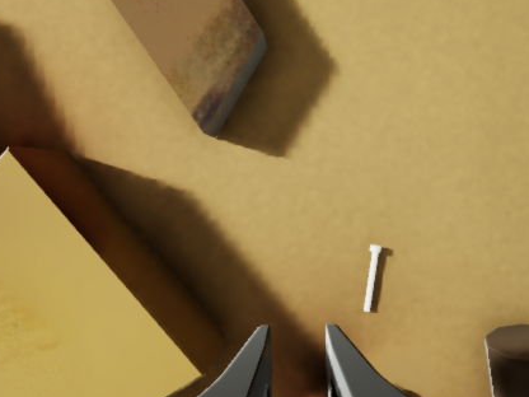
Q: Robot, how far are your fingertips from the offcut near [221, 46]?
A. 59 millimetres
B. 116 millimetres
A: B
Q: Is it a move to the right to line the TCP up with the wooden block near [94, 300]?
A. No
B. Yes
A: A
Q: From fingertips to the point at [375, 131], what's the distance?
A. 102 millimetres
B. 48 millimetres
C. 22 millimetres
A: A
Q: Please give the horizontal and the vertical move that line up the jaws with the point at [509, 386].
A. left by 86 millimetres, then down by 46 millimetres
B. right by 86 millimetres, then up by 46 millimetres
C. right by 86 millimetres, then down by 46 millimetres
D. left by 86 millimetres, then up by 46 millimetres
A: C
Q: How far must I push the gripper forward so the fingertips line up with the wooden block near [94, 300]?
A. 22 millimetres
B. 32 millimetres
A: B
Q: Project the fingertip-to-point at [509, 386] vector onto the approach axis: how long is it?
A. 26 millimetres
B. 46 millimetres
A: A
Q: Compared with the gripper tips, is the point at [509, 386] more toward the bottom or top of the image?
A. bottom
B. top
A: A
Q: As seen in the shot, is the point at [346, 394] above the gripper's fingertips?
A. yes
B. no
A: B
